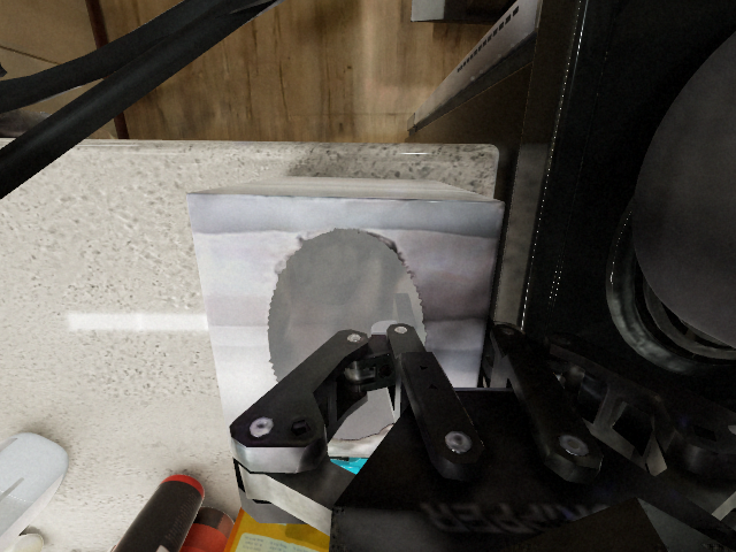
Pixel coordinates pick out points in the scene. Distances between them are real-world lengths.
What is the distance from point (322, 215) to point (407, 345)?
0.180 ft

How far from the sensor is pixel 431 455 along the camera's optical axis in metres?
0.071

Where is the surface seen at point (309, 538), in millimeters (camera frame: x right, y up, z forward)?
(-56, -252, 308)

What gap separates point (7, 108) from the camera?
2.38 inches

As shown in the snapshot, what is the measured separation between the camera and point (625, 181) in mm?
183

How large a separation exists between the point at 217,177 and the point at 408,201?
0.589 ft

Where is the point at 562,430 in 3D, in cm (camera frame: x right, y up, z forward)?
(4.5, -3.6, 7.4)

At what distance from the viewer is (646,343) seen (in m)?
0.212

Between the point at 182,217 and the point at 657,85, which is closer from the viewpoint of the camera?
the point at 657,85

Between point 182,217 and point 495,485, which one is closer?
point 495,485

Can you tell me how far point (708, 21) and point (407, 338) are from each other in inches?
8.48

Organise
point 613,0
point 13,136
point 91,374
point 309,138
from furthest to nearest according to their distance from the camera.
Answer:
point 309,138 > point 13,136 > point 91,374 > point 613,0

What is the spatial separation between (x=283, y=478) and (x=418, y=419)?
3.5 centimetres

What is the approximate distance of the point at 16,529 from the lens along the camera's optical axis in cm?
28.4

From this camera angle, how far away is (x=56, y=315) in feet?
0.894

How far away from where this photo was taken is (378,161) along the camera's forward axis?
0.749ft

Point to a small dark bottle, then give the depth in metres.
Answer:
(185, 497), 0.313 metres

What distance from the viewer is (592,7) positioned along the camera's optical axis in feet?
0.487
